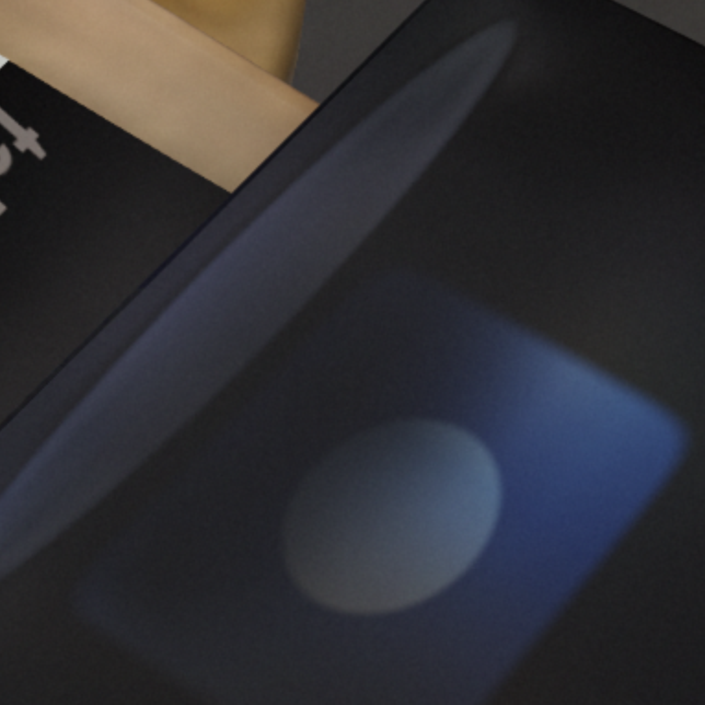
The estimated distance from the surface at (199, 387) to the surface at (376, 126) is 5.2 cm.
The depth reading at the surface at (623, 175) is 57.6 cm.
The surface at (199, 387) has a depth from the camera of 54.6 cm.
